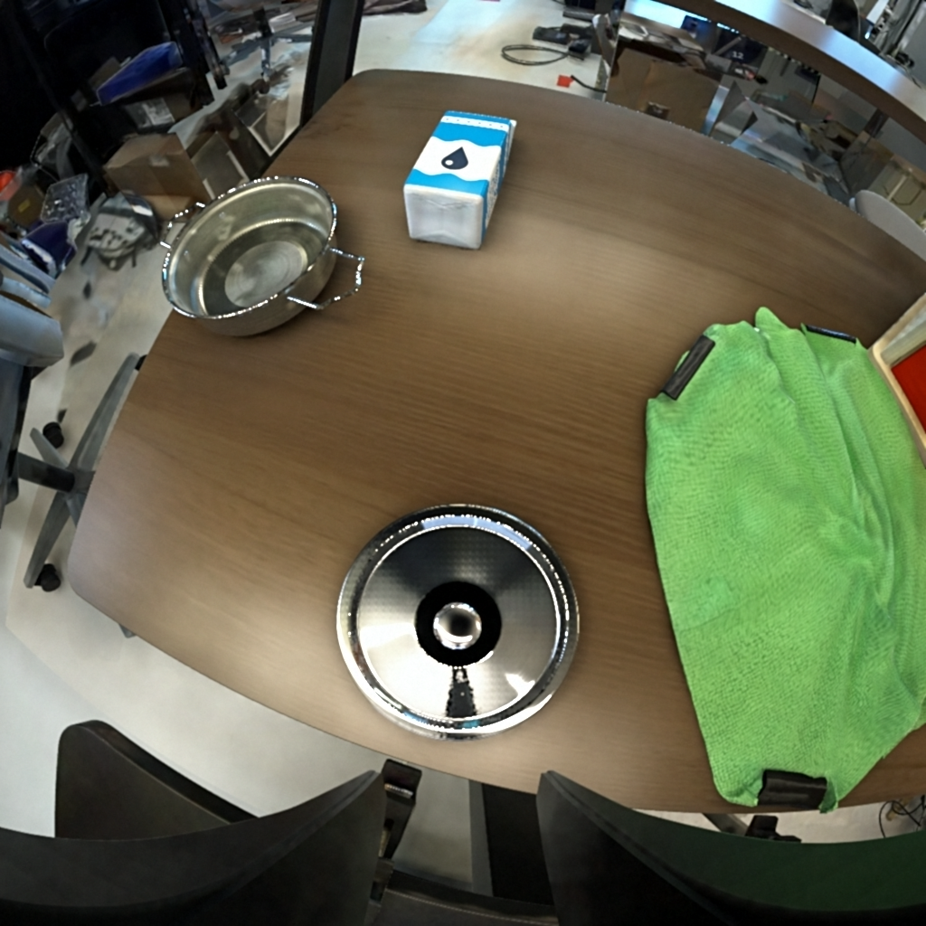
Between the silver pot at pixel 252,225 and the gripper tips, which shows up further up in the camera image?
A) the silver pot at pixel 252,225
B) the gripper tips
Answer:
A
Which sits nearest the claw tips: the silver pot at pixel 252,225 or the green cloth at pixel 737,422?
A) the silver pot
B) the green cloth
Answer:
B
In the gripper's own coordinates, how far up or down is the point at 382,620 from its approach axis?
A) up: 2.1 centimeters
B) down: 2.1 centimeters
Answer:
B
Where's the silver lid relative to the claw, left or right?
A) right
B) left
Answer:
A
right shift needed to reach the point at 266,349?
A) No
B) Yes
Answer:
A
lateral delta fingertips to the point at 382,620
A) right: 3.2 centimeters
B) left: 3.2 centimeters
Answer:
B
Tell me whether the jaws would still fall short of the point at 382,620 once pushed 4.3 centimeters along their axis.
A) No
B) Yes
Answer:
B
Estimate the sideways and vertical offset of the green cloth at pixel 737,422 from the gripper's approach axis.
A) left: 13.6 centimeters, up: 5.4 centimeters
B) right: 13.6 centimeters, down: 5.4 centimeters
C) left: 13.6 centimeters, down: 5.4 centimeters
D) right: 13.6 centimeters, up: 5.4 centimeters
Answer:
D
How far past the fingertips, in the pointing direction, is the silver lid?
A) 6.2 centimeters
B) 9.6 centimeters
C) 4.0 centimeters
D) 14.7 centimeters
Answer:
B
